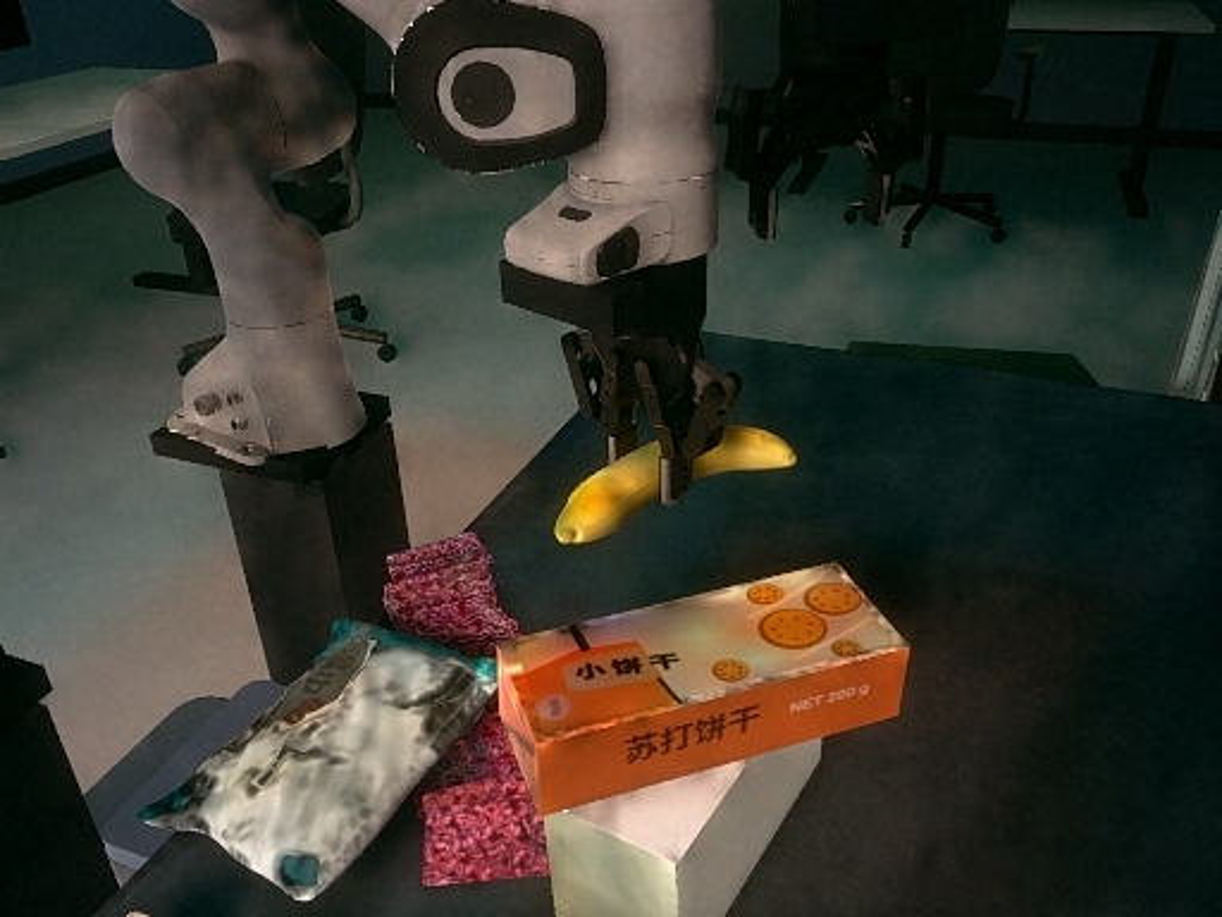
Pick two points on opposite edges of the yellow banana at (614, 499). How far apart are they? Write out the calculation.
Actual size ≈ 3.7 cm
Endpoints: (595, 472), (628, 517)
Size in the image = √((628 − 595)² + (517 − 472)²) = 56 px
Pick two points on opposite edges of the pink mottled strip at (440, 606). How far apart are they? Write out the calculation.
Actual size ≈ 8.9 cm
Endpoints: (393, 617), (495, 595)
Size in the image = √((495 − 393)² + (617 − 595)²) = 104 px
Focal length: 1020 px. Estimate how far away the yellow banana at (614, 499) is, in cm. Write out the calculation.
Distance = focal length × actual size / size in the image = 1020 × 3.7 / 56 = 67.4 cm
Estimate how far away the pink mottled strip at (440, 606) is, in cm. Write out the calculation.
Distance = focal length × actual size / size in the image = 1020 × 8.9 / 104 = 87.3 cm
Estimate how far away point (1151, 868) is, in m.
0.644
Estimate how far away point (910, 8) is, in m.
0.608
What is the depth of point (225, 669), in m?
1.921
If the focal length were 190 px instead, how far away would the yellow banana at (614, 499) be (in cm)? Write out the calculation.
Distance = focal length × actual size / size in the image = 190 × 3.7 / 56 = 12.6 cm
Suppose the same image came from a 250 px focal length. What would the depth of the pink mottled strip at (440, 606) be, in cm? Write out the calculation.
Distance = focal length × actual size / size in the image = 250 × 8.9 / 104 = 21.4 cm
